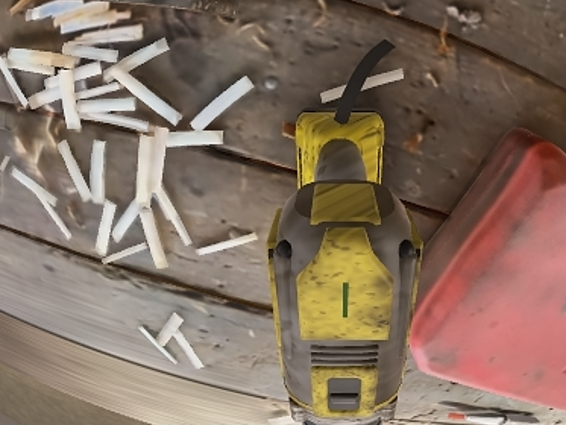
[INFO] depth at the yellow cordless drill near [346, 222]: 11.6 cm.
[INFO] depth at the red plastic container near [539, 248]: 24.9 cm.
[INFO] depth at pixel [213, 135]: 33.4 cm.
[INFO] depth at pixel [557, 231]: 24.1 cm.
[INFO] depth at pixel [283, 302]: 12.8 cm.
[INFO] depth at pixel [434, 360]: 30.9 cm.
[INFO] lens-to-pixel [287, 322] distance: 13.2 cm.
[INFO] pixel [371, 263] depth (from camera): 11.2 cm.
